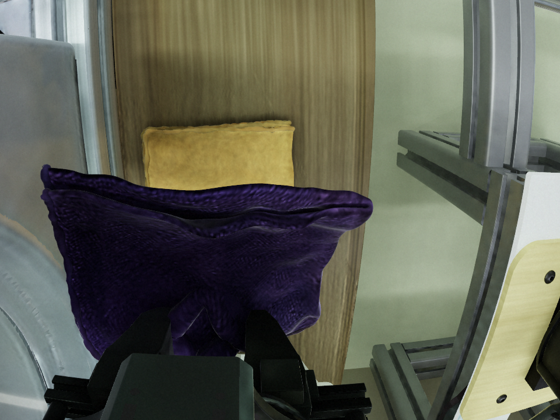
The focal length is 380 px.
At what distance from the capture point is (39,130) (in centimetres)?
15.3

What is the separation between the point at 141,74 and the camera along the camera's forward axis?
0.750ft

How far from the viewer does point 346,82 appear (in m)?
0.241

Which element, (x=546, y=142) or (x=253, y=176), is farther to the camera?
(x=546, y=142)

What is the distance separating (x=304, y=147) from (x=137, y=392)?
0.688 feet

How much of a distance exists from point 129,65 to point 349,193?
0.186 m

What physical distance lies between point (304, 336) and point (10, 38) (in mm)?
287

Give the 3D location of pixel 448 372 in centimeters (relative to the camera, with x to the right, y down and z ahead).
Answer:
(13.7, 12.8, 27.0)

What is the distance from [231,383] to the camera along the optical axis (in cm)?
6.8

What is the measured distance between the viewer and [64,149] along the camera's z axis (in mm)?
179

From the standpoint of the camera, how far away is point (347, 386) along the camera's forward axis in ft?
0.355

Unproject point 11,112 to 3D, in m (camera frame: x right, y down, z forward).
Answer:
(-0.110, -0.041, 0.128)

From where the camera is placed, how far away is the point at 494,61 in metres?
0.206

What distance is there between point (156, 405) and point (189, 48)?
0.219 meters

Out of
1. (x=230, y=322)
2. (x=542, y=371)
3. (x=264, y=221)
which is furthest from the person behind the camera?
(x=542, y=371)

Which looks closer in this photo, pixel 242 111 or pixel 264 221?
pixel 264 221

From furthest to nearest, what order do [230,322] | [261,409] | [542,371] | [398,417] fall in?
1. [398,417]
2. [542,371]
3. [230,322]
4. [261,409]

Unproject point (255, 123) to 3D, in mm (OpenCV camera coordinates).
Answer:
(-15, -54, 238)

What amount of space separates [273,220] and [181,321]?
0.051 m

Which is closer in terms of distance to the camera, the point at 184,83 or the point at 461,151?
the point at 184,83

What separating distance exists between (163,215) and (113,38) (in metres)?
0.181

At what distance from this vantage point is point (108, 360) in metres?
0.099

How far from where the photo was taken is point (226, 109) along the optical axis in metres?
0.241
